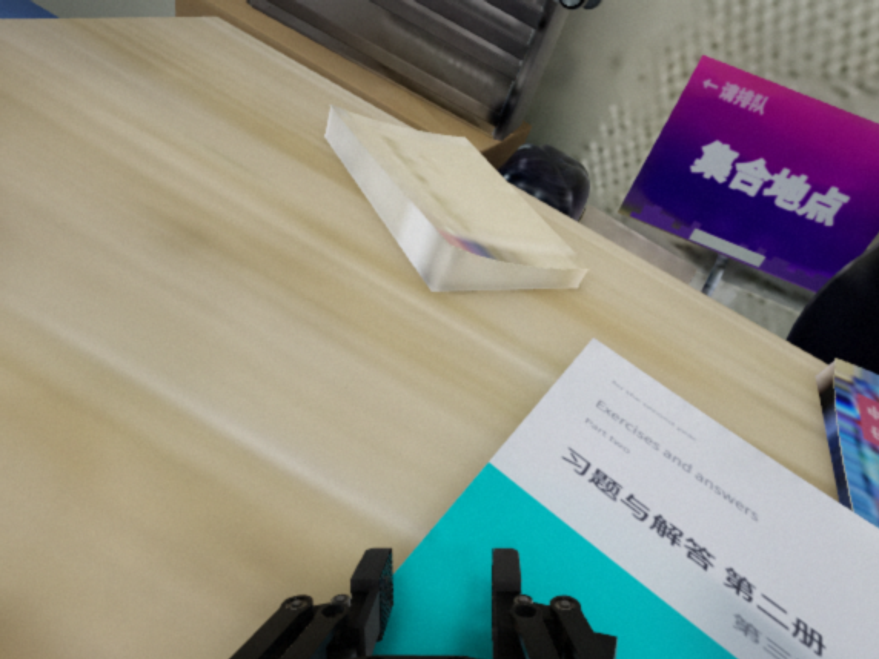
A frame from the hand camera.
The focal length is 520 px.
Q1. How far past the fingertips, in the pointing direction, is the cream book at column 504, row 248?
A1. About 0.212 m.

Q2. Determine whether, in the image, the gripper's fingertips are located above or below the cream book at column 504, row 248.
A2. Below.

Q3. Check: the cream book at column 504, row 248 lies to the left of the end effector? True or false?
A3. False.

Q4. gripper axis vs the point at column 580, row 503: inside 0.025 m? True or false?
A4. False.

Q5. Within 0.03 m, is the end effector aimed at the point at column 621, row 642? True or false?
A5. False.

